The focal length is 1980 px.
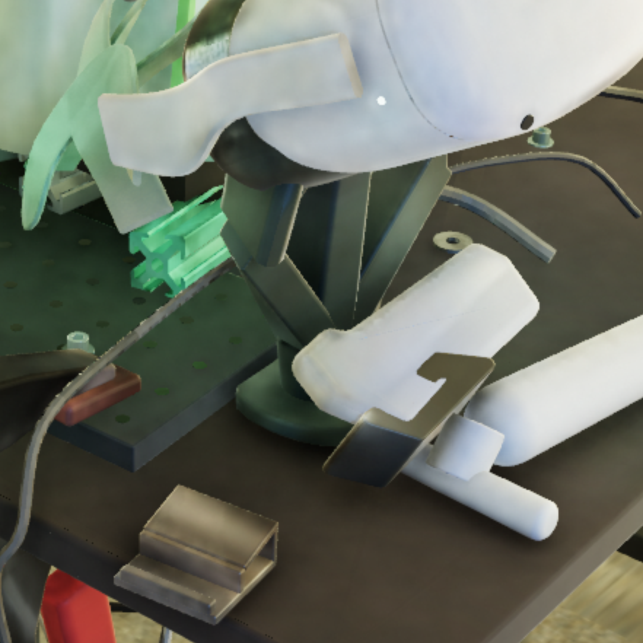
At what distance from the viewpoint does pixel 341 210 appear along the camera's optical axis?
0.759 meters

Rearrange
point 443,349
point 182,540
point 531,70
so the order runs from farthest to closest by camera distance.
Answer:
point 443,349 → point 182,540 → point 531,70

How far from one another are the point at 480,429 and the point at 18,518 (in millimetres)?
176

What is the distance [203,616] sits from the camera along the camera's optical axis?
0.685 metres

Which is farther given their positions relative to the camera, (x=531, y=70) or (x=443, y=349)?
(x=443, y=349)

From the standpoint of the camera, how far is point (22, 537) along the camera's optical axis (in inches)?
28.56

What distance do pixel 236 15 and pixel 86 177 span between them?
269 mm

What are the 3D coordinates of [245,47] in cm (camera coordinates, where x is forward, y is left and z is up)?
(67.5, 2.6, 9.4)

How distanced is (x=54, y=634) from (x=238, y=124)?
26.3 centimetres

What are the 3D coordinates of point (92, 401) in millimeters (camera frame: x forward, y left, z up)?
(771, 89, -31)

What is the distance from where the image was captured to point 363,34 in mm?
642

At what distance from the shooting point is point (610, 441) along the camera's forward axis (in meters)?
0.803

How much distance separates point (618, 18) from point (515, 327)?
14.5cm

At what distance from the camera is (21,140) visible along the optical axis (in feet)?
2.833

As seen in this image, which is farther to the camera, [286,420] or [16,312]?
[16,312]

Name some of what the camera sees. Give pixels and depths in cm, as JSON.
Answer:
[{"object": "metal bracket", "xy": [216, 556], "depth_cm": 69.7}, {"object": "cord", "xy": [136, 333], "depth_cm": 77.1}]

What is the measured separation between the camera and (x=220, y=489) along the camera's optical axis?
0.759 meters

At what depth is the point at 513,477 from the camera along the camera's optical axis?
77.6cm
